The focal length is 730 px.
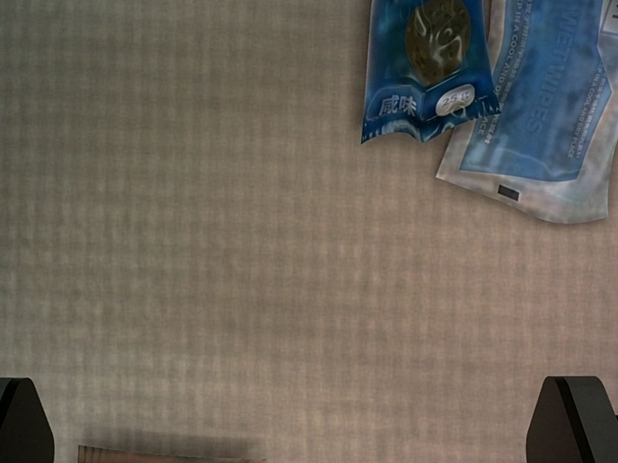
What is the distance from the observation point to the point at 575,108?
329mm

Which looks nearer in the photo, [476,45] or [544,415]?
[544,415]

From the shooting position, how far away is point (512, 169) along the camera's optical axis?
332mm

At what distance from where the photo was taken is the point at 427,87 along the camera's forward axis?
0.305m

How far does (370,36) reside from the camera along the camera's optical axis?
1.051 ft

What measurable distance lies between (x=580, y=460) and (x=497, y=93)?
0.255m

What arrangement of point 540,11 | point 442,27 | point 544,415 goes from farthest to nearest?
1. point 540,11
2. point 442,27
3. point 544,415

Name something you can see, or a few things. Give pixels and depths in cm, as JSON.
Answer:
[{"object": "blue snack packet", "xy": [413, 45], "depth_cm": 30.6}]

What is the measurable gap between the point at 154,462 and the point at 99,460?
0.025 meters

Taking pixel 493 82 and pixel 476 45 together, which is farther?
pixel 493 82

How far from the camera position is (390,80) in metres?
0.309

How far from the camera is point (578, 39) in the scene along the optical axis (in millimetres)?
327

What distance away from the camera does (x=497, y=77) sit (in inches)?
12.93

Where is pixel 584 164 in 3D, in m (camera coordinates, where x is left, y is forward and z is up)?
(-0.124, 0.329, 0.030)

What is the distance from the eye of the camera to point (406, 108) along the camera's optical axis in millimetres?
320

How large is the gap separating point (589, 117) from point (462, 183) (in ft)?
0.209

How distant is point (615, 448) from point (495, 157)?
0.247 meters

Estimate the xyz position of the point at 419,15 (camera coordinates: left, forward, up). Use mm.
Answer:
(-46, 306, 91)
